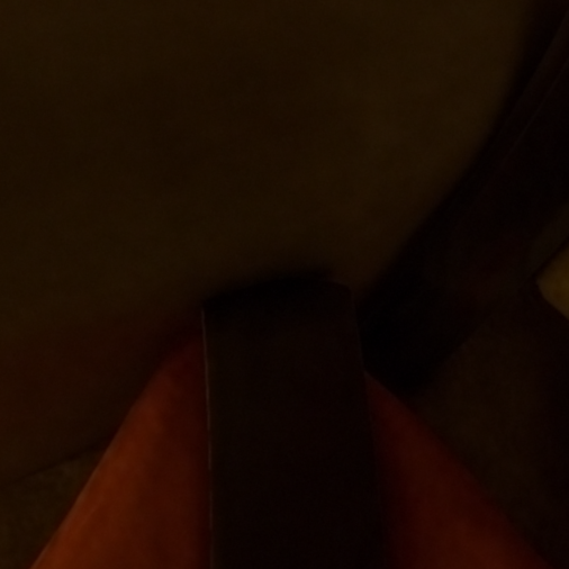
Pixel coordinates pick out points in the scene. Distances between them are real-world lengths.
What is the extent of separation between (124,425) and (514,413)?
0.219 m

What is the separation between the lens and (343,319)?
0.141 m

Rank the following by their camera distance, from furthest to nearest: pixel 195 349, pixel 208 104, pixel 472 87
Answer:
pixel 195 349
pixel 472 87
pixel 208 104

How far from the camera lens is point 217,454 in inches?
4.13

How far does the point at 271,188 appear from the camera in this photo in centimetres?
10.3

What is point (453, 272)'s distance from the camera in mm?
160

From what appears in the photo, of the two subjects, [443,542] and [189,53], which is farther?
[443,542]

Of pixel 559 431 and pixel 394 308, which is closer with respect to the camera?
pixel 394 308

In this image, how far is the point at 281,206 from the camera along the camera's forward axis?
10.9 centimetres

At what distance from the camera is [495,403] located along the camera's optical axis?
227mm

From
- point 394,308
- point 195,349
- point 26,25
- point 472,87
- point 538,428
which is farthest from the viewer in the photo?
point 538,428

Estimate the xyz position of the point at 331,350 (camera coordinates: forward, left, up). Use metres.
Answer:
(0.132, -0.015, -0.020)

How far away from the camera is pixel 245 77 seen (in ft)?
0.276

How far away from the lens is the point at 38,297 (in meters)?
0.089

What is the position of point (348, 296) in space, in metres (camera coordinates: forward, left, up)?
(0.149, -0.022, -0.004)

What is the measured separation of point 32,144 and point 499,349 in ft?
0.843

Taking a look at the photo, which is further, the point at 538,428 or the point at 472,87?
the point at 538,428

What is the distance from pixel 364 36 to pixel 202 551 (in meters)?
0.144

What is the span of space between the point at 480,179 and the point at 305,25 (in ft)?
0.269

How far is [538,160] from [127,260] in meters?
0.126

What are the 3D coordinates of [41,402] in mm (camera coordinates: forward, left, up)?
(153, 102, -46)

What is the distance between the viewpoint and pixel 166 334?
6.25 inches

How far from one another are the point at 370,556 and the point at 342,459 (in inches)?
1.10
